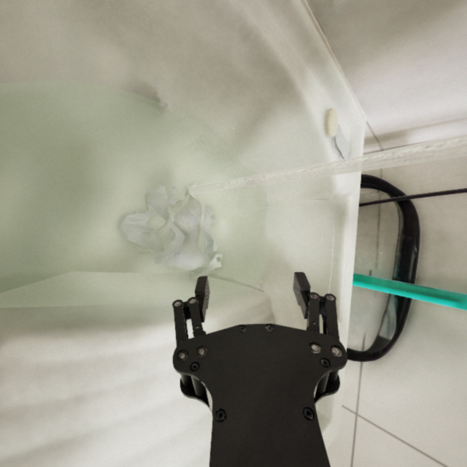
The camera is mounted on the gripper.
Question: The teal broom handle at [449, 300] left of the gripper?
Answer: no

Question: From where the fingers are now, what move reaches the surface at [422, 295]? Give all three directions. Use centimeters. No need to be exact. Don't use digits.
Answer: thirty-one centimetres to the right, fifteen centimetres down and fifteen centimetres forward

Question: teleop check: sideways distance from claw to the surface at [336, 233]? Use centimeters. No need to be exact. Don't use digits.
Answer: sixteen centimetres to the right

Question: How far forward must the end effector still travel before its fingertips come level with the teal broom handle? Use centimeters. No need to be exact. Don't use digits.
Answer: thirteen centimetres

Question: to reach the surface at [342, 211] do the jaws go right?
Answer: yes

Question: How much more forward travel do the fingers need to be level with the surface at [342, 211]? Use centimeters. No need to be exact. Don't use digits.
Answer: twenty centimetres

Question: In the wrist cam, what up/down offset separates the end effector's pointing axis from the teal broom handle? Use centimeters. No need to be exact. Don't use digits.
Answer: fourteen centimetres down

